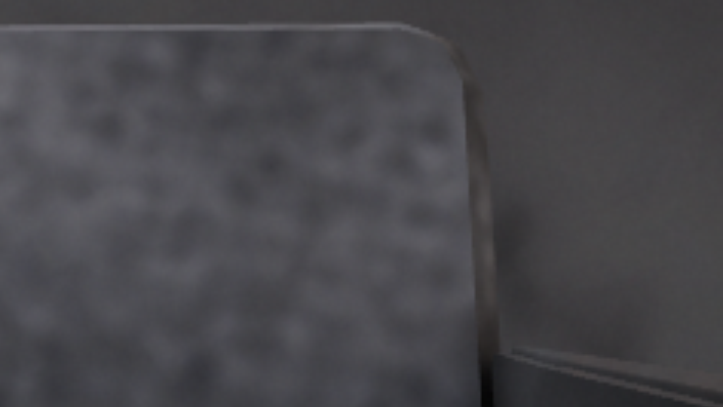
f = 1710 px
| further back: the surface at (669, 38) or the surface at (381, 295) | surface at (669, 38) |
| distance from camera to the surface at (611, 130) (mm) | 219 |
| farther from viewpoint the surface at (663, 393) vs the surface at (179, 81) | surface at (179, 81) |
